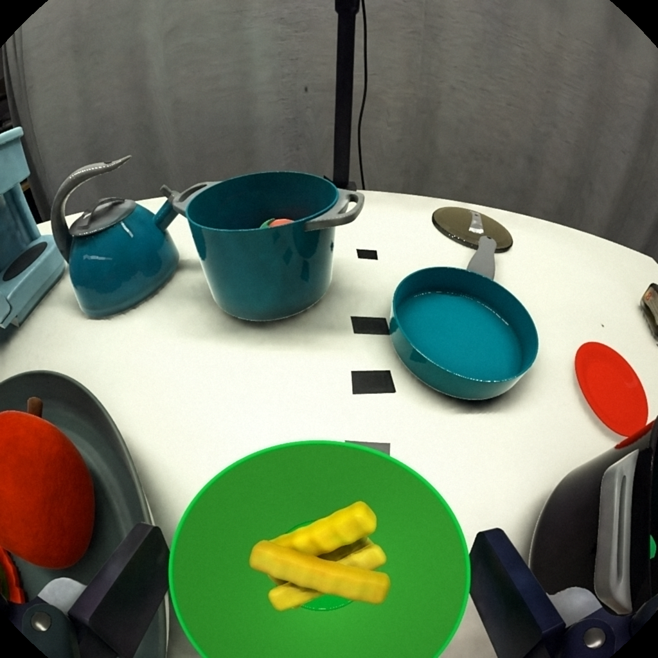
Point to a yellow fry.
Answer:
(289, 561)

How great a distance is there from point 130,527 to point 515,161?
1050 millimetres

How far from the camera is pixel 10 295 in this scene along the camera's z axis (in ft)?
0.627

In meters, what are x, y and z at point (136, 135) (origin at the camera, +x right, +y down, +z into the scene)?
(-0.607, -0.611, 0.661)

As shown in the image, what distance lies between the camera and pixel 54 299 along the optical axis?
0.804ft

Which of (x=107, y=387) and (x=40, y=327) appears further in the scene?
(x=40, y=327)

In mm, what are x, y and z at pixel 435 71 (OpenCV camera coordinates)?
(276, -668, 535)

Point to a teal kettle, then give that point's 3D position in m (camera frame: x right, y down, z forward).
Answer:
(130, 261), at (-0.173, -0.058, 0.215)

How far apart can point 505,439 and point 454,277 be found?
5.48 inches

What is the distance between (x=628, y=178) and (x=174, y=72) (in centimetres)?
149.7

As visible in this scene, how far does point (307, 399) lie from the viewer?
0.178 metres

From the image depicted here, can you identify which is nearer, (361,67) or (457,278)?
(457,278)

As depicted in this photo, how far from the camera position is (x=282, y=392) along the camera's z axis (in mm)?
181

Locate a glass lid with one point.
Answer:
[460,229]

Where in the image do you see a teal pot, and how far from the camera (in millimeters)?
(275, 290), 198 millimeters

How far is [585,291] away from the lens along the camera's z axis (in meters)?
0.266

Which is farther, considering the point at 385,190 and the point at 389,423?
the point at 385,190

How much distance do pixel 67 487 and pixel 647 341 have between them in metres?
0.522

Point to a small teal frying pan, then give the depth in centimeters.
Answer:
(470,328), 21.7 centimeters

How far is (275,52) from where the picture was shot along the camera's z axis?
528mm

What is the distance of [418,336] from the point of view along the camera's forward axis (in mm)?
211

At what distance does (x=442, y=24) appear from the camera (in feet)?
1.403
